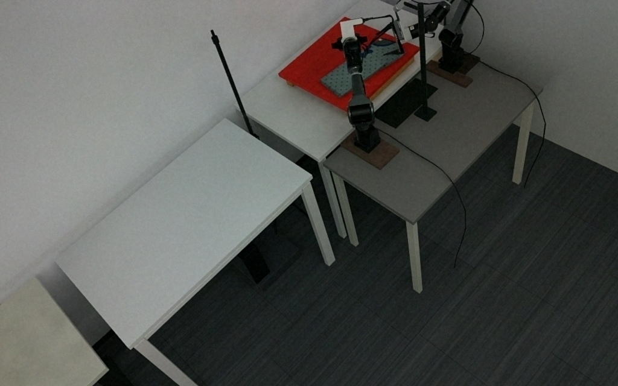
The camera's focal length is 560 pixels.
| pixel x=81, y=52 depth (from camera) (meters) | 2.09 |
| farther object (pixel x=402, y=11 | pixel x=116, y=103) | pixel x=402, y=11 |
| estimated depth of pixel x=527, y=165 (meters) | 3.10 |
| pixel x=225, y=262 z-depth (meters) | 2.29 |
